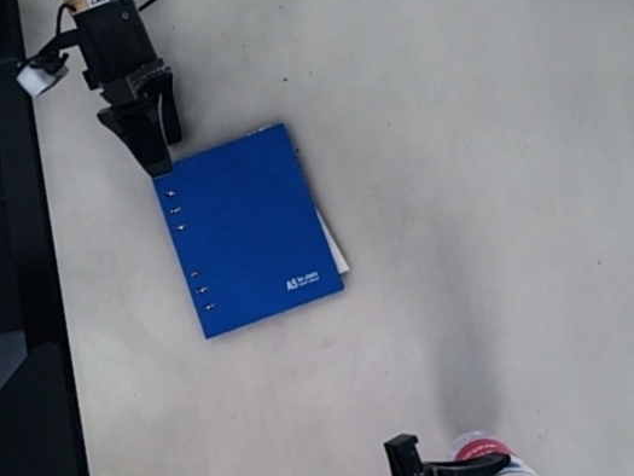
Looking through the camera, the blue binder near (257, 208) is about 591 mm away.
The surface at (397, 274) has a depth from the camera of 597 mm.
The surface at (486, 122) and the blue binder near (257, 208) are 257 mm apart.
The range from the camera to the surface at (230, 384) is 598 mm.
